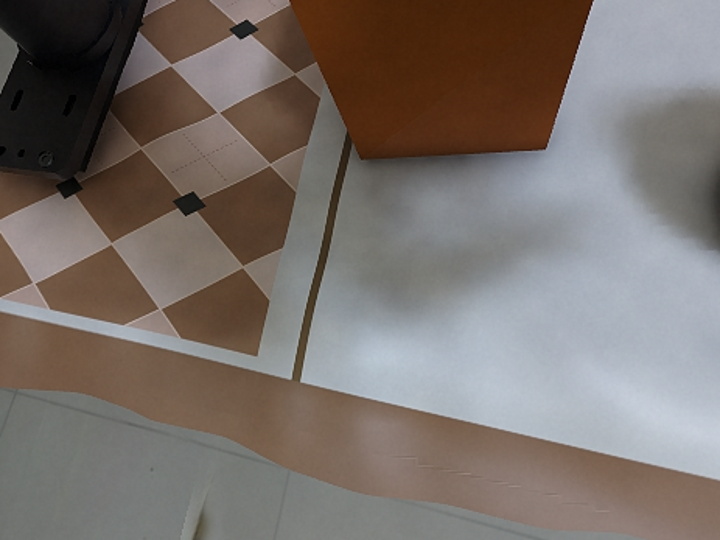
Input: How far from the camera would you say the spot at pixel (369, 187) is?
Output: Approx. 287 millimetres.
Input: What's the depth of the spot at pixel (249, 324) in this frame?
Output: Approx. 276 millimetres.
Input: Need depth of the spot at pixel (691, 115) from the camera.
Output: Approx. 275 millimetres.
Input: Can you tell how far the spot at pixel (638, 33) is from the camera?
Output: Approx. 291 millimetres.
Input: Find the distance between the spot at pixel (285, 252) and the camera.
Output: Approx. 283 millimetres.
